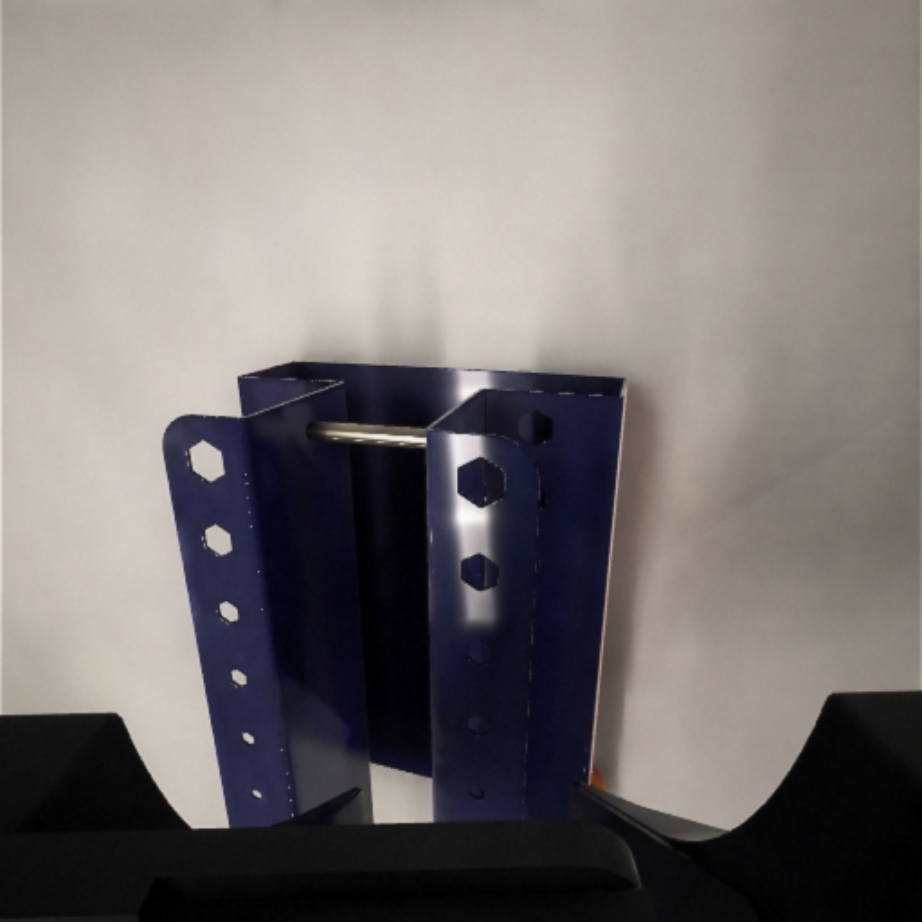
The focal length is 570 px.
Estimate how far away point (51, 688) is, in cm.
33.1
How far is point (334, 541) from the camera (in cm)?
17.7
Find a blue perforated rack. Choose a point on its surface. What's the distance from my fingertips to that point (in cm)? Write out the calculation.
Where the fingertips would meet: at (467, 799), depth ≈ 14.3 cm
Blue perforated rack: at (400, 503), depth ≈ 21.9 cm
Ahead = object depth - fingertip depth = 21.9 - 14.3 = 7.6 cm
Right of the fingertips ≈ -2.5 cm
Down from the fingertips ≈ -6.9 cm
Straight-line distance = √(ahead² + right² + down²) = √(7.6² + (-2.5)² + (-6.9)²) = 10.6 cm
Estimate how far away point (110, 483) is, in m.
0.265
